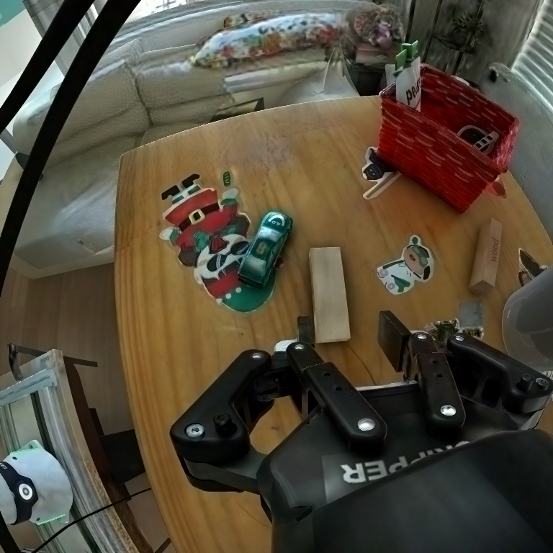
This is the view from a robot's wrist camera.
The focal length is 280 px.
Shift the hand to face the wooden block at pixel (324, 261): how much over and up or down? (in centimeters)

Translate 0.5 centimetres left and 2.7 centimetres up.

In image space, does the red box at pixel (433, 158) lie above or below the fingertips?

In the picture, the red box at pixel (433, 158) is above the fingertips.

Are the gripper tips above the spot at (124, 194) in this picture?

No.

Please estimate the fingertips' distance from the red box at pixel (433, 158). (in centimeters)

19.0 centimetres away.

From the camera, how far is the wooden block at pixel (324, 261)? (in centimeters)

Roughly 22.3 centimetres from the viewpoint.

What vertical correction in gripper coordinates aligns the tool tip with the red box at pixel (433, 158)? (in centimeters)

Move 12.5 centimetres up.

